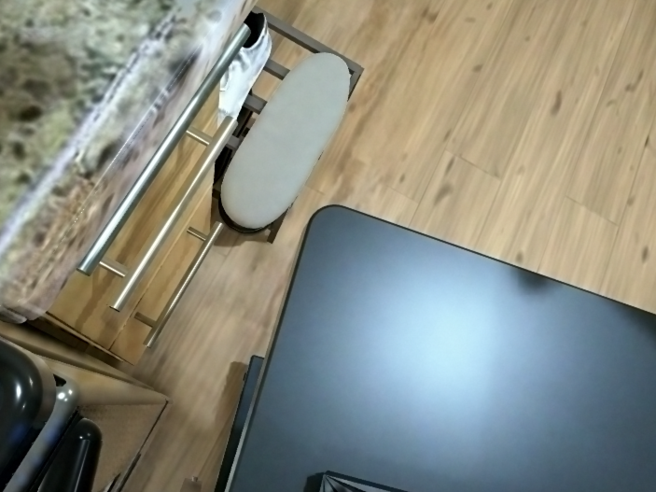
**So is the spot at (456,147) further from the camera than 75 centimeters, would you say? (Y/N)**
Y

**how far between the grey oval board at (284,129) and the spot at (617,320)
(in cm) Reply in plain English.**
About 55.4 centimeters, straight-line.

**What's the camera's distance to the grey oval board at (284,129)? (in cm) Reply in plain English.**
Roughly 80.0 centimeters from the viewpoint.

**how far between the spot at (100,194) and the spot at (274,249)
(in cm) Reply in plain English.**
approx 90.1 centimeters

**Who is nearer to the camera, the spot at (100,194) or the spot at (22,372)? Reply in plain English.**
Looks like the spot at (22,372).

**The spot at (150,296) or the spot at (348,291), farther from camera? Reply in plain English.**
The spot at (150,296) is the farther one.

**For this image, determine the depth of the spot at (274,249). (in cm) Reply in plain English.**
I'd estimate 112.8 centimeters.

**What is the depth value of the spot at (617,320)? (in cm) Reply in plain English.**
I'd say 35.1 centimeters.

